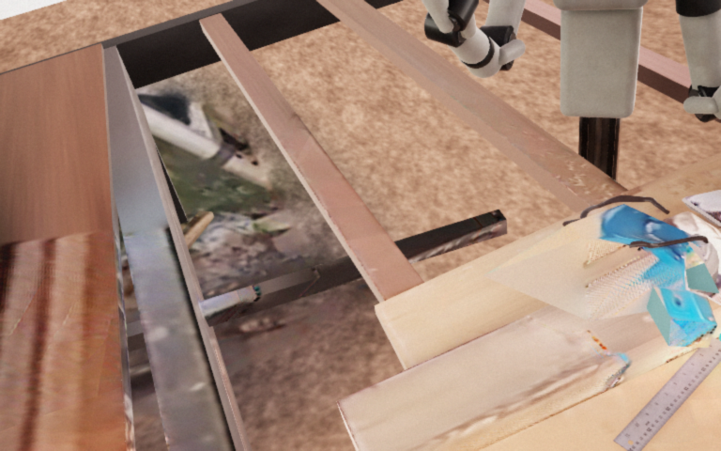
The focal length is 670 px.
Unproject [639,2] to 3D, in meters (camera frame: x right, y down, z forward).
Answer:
(0.580, -0.463, 1.389)

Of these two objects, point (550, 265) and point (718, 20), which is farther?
point (718, 20)

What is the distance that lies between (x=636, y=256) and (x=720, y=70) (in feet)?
1.785

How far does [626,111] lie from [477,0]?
723 millimetres

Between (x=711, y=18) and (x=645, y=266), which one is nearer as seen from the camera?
(x=645, y=266)

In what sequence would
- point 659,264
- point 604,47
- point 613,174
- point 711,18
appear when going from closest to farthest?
point 659,264
point 711,18
point 604,47
point 613,174

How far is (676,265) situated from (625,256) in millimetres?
76

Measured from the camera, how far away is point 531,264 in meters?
1.168

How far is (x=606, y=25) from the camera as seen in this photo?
1471mm

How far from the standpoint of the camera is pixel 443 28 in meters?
1.022

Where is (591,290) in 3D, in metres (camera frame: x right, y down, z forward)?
(0.378, 0.106, 1.091)

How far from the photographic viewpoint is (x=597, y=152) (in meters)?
1.807

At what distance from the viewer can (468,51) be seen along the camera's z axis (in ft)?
3.799

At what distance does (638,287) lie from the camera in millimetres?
1061

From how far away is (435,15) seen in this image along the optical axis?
100.8 centimetres

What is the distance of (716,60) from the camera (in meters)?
1.338

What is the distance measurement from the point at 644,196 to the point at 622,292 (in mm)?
400
